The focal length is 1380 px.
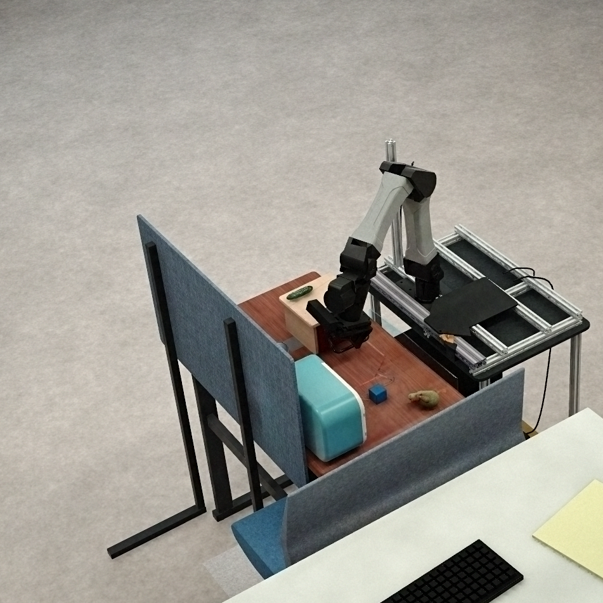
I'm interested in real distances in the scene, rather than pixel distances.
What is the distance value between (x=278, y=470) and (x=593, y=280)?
1336mm

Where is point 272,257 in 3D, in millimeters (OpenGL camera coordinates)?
(-102, 156, -4916)

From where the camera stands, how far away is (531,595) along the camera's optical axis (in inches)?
104.51

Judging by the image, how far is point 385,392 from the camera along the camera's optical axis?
319.9cm

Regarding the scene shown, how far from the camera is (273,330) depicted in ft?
11.37

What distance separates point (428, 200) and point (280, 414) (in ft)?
2.12

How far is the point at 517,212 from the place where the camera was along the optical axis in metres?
5.01

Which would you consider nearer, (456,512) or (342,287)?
(456,512)

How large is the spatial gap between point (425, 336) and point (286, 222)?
1744 millimetres

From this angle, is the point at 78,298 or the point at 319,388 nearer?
the point at 319,388

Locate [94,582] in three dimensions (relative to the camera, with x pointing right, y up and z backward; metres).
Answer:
(-0.566, -0.767, -3.751)

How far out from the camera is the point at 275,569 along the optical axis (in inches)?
121.45

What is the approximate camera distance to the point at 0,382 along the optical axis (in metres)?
4.49

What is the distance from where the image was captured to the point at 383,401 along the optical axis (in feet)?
10.53

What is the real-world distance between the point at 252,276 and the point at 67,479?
1.10 meters

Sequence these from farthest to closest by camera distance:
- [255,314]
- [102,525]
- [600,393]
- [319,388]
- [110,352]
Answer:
[110,352] → [600,393] → [102,525] → [255,314] → [319,388]

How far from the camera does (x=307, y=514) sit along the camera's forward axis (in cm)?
287.9
